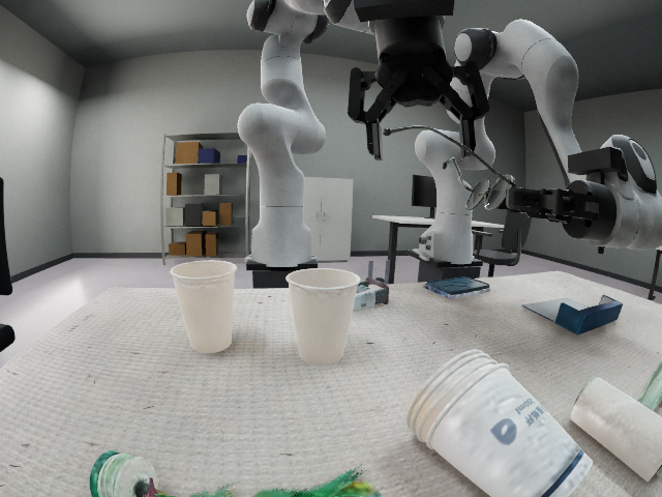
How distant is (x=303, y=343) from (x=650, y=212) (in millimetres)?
481

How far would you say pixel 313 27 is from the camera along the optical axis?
0.580m

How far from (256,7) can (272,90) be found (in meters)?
0.228

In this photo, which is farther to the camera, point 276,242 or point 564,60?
point 276,242

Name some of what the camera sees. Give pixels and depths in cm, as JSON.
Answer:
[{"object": "lint roller", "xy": [608, 410], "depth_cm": 11.3}, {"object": "open blue tray", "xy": [560, 310], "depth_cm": 33.9}, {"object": "eyeglasses", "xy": [479, 188], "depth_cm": 34.5}]

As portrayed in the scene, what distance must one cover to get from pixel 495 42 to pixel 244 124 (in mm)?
572

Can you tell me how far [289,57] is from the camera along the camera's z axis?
1.992 feet

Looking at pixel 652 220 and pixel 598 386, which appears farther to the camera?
pixel 652 220

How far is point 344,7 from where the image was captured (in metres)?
0.281

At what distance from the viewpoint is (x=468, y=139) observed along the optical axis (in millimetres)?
246

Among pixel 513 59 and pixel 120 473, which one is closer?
pixel 120 473

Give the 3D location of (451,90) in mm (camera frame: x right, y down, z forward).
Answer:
(119, -156, 235)

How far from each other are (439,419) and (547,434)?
64 mm

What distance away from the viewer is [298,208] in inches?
26.40

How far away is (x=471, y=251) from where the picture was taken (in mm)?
775

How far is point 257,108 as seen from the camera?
0.557 metres

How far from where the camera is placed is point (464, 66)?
0.235m

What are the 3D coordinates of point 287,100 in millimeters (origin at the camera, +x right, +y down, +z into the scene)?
(-112, -375, 654)
